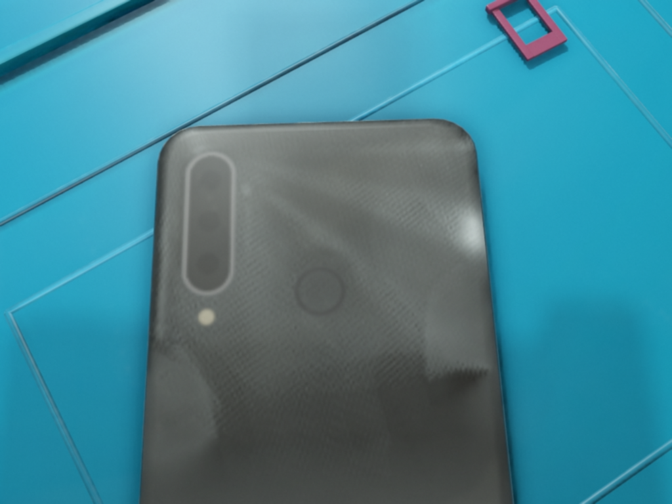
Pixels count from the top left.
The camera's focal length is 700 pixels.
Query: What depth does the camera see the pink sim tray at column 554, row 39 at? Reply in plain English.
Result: The depth is 17.9cm.
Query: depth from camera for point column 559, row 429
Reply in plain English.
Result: It's roughly 15.1cm from the lens.
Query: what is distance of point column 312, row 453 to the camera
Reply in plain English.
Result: Somewhere near 14.1cm.
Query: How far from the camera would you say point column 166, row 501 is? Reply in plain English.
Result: The depth is 13.8cm.
